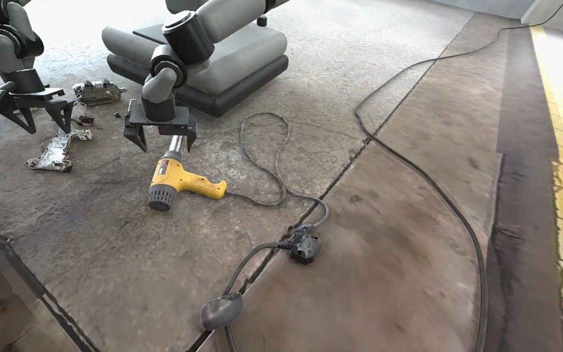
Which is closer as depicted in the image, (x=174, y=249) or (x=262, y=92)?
(x=174, y=249)

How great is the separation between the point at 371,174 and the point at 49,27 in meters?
1.671

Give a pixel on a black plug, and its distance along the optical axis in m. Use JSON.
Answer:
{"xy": [302, 252], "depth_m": 0.439}

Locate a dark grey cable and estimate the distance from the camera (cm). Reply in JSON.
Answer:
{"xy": [483, 329], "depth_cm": 39.0}

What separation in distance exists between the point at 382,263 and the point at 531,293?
30.2 centimetres

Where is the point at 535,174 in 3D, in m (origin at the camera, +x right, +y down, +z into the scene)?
(0.835, -0.005, 0.712)

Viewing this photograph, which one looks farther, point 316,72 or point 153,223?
point 316,72

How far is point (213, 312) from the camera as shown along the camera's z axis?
0.318 m

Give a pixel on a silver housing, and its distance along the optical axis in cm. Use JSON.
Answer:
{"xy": [49, 158], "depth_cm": 55.0}

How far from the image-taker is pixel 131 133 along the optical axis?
426mm

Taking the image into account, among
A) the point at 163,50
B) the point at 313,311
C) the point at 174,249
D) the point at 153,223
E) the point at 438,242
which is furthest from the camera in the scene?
the point at 438,242

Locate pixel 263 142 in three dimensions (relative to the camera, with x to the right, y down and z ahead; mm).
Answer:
(-60, -110, 704)

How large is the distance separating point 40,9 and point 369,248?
2.056 m

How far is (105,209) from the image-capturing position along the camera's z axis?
49.3 cm

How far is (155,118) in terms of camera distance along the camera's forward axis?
0.417 meters

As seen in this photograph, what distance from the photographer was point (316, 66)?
1.150m

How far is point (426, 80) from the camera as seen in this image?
1189mm

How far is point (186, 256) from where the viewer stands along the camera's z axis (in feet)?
1.464

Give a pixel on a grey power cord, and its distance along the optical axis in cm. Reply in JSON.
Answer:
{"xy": [281, 181], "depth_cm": 58.8}

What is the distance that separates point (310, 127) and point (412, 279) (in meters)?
0.542

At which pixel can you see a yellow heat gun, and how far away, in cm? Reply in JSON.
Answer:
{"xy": [171, 178], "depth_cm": 50.7}

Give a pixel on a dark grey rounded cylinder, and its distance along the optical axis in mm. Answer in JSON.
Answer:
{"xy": [226, 307], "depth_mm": 324}

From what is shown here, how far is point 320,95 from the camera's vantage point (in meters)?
0.946
